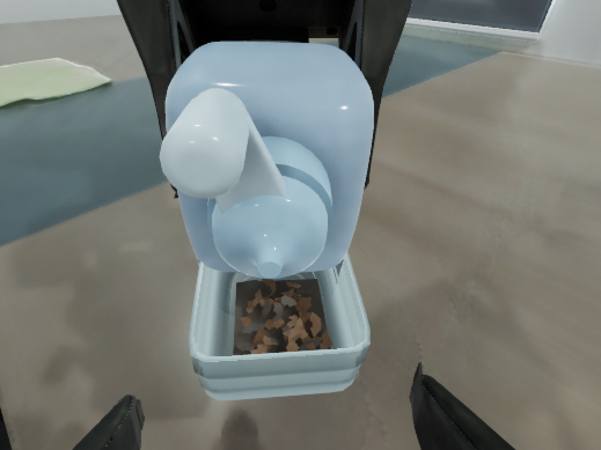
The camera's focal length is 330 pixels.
What depth does the camera see point (426, 414) at? No need to be exact. Spell it out. -> Four inches
Which sits closer to the camera, the light blue container at (299, 155) or point (308, 324), in this frame? -> The light blue container at (299, 155)
In terms of depth, which comes first from the camera: point (242, 194) or point (352, 167)? -> Point (242, 194)
Point (479, 422) closer than 2 inches to the lens? Answer yes or no. -> No
Give me the direct distance from point (294, 304) to point (352, 167). No need to be exact. Spell it out. -> Two inches
